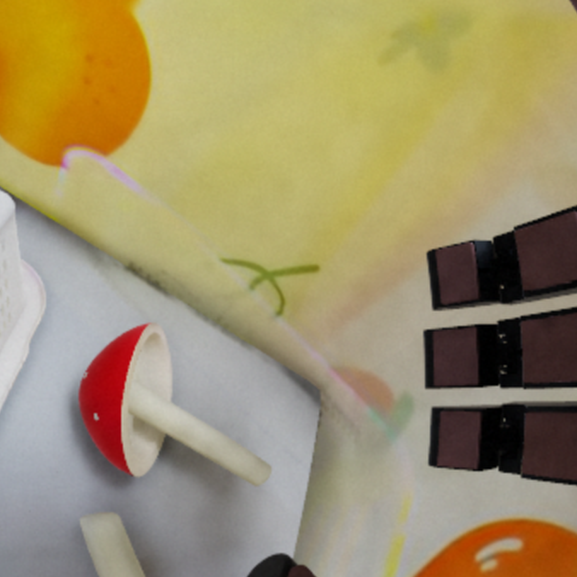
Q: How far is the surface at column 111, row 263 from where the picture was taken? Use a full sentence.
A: The photo places the surface at column 111, row 263 at a depth of 342 mm.
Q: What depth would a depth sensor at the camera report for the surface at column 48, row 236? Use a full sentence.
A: The z-distance from the camera to the surface at column 48, row 236 is 311 mm.
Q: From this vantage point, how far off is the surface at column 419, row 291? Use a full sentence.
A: Along the camera's viewing axis, the surface at column 419, row 291 is 301 mm out.
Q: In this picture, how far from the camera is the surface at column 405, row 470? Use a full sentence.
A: From where the picture was taken, the surface at column 405, row 470 is about 305 mm away.
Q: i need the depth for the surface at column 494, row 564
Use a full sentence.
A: The z-distance from the camera to the surface at column 494, row 564 is 189 mm.
